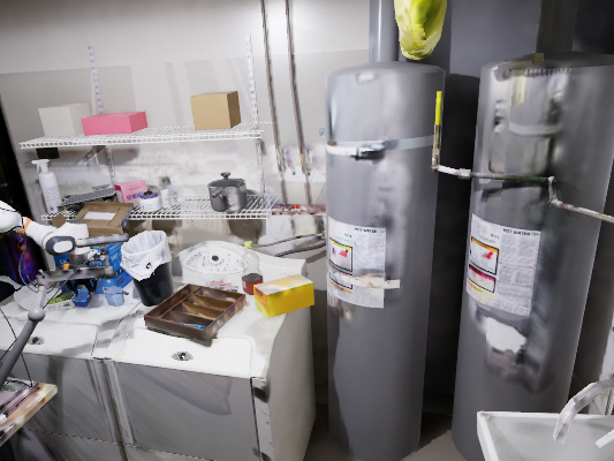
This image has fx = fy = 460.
Please tell me the depth of the trash bin at (150, 257) as seen from the camera.
1.88 meters.
What's the depth to the brown wooden tray at (201, 301)?
1.97 meters.
is the gray pot at (221, 204) nearer to camera compared to the yellow box at (270, 293)
Nope.
From the brown wooden tray at (201, 301), how far is the yellow box at (270, 293)?
0.34 meters.
Is distance camera to the laundry appliance at (210, 412) smaller than 0.9 meters?
Nope.
Let me know the depth of the spot at pixel (137, 73).
2.30 meters.
How far from the camera would you say the spot at pixel (301, 21) is?
2.10 meters.
How far does the gray pot at (221, 204) sit from the trash bin at (150, 257)?
0.44 meters.
